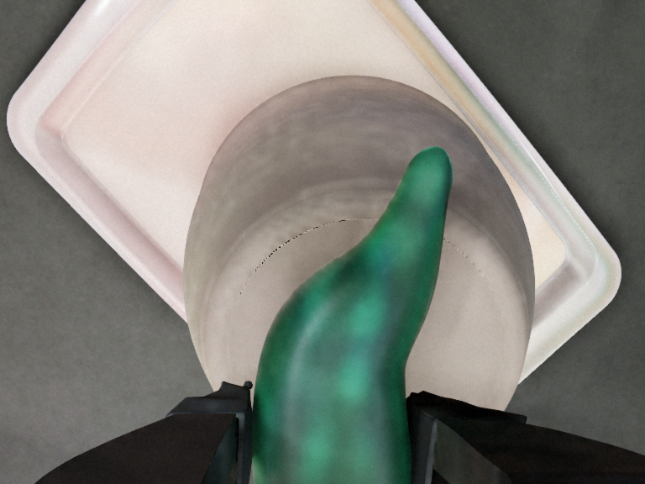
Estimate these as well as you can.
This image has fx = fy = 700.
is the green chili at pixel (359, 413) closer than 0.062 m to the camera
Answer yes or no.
no
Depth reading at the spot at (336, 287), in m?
approx. 0.132 m
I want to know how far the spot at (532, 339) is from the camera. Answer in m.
approx. 0.289 m
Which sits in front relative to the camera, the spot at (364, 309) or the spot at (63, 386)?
the spot at (364, 309)
